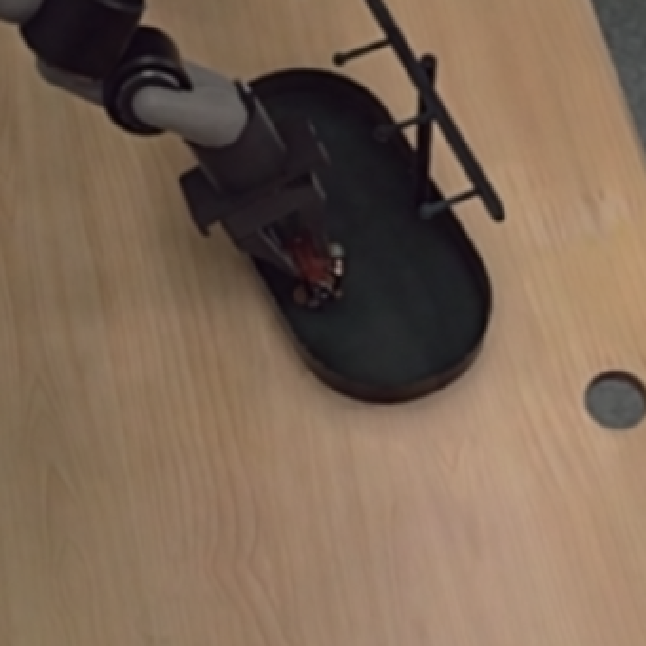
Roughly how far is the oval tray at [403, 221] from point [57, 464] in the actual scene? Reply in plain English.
approx 324 millimetres
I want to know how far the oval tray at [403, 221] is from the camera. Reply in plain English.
Approximately 1180 millimetres.
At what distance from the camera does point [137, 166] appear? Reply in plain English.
Its depth is about 1211 millimetres.
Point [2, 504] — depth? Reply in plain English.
1083 millimetres from the camera.
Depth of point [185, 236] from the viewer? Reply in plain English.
That's 1181 millimetres.
